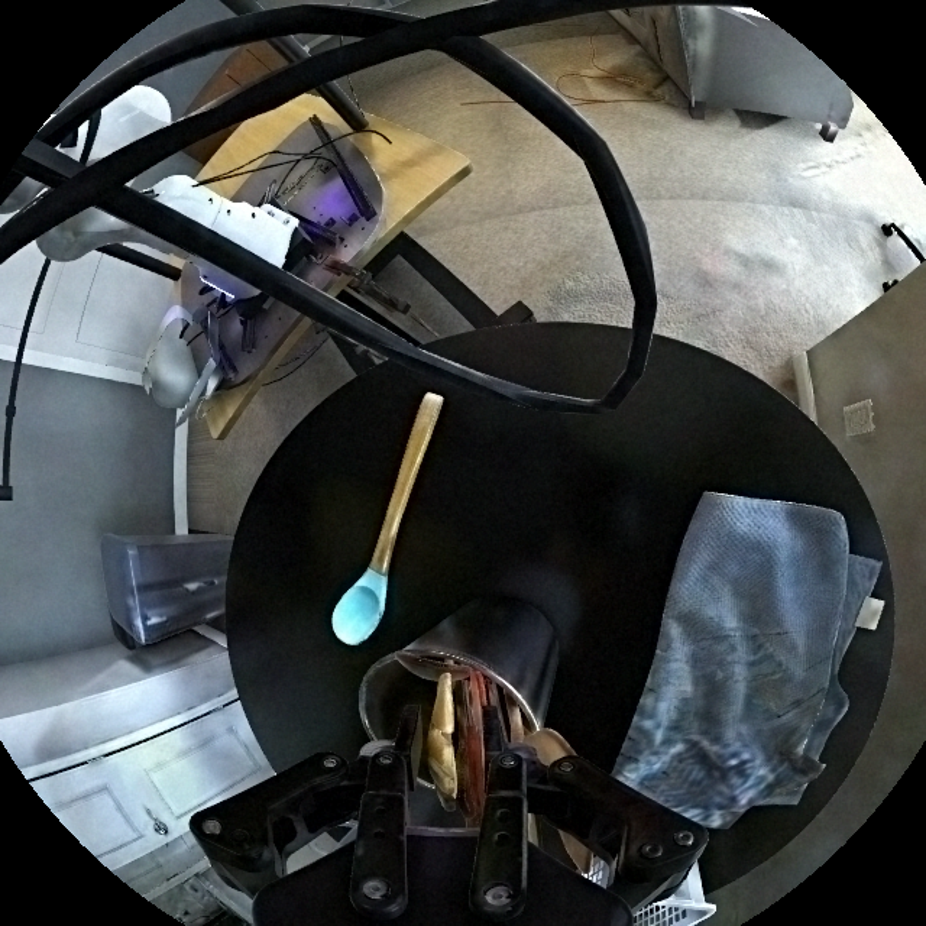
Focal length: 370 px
Operator: Is the blue spoon seen at (360,605) beyond where the jaws end up after a 9 inches advance along their pointing direction?
A. No B. Yes
Robot: B
Operator: The grey blue cloth seen at (782,654): how far in front of the fingers, along the direction the hand points?
A. 4.4 inches B. 6.7 inches
Robot: A
Operator: Estimate the gripper-frame move that brings the fingertips to the spot at pixel (712,460).
A. right 9.7 inches / up 5.2 inches / forward 6.1 inches B. left 9.7 inches / down 5.2 inches / forward 6.1 inches C. left 9.7 inches / up 5.2 inches / forward 6.1 inches D. right 9.7 inches / down 5.2 inches / forward 6.1 inches
Robot: A
Operator: where's the spot at pixel (750,391) from the tool tip, lateral vertical and depth
A. right 11.5 inches / down 7.9 inches / forward 5.3 inches B. right 11.5 inches / up 7.9 inches / forward 5.3 inches C. left 11.5 inches / up 7.9 inches / forward 5.3 inches D. left 11.5 inches / down 7.9 inches / forward 5.3 inches
Robot: B
Operator: Gripper-to-spot at pixel (709,728) alignment offset, please.
A. left 10.5 inches / down 6.1 inches B. left 10.5 inches / up 6.1 inches C. right 10.5 inches / up 6.1 inches D. right 10.5 inches / down 6.1 inches
Robot: D
Operator: gripper axis vs the blue spoon seen at (360,605): inside 2 inches?
A. Yes B. No
Robot: B
